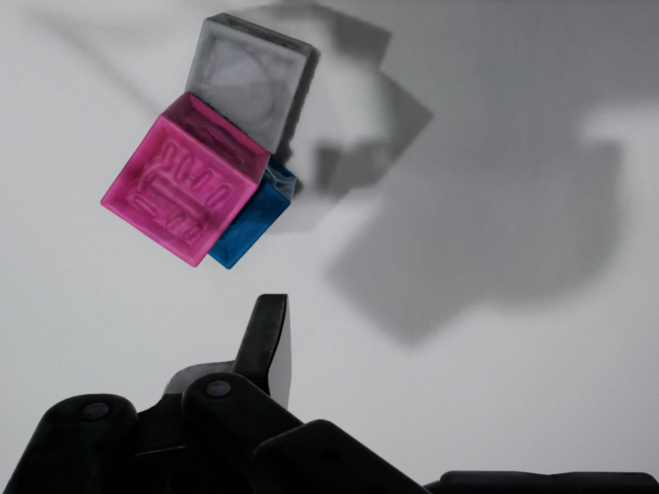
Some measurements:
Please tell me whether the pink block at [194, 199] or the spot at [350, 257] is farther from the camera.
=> It would be the spot at [350, 257].
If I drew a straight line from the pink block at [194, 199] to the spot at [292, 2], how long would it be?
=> Roughly 0.139 metres.
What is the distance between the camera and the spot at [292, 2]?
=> Estimated at 0.397 metres.
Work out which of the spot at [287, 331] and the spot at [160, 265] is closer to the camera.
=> The spot at [287, 331], by the look of it.
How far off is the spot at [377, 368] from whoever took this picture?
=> 0.483 metres, roughly.
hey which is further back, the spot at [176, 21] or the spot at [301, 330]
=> The spot at [301, 330] lies farther out.
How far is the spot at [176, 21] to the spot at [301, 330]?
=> Roughly 0.208 metres.
